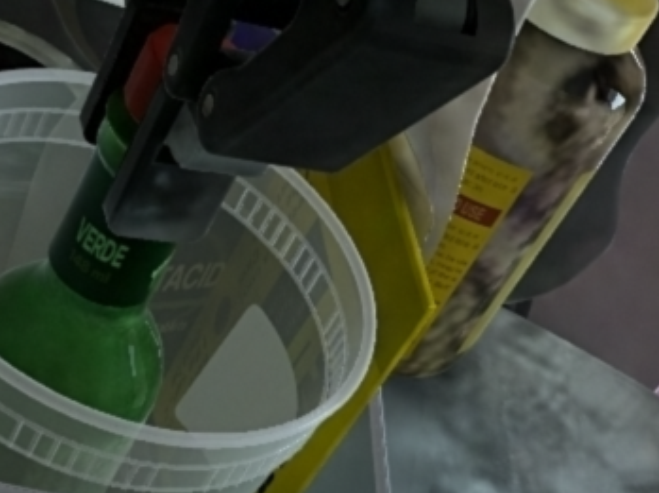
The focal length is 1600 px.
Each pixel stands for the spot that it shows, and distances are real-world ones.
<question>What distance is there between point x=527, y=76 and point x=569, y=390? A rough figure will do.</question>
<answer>approx. 0.17 m</answer>
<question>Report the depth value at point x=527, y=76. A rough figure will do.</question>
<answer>approx. 0.50 m</answer>
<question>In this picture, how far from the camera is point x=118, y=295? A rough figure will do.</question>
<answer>approx. 0.34 m</answer>
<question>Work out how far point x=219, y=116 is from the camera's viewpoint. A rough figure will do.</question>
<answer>approx. 0.27 m</answer>
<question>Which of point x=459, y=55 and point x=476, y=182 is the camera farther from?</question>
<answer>point x=476, y=182</answer>
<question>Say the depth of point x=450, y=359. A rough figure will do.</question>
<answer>approx. 0.58 m</answer>
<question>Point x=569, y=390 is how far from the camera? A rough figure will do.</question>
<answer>approx. 0.62 m</answer>
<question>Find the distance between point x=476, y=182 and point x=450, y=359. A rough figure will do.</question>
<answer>approx. 0.09 m</answer>
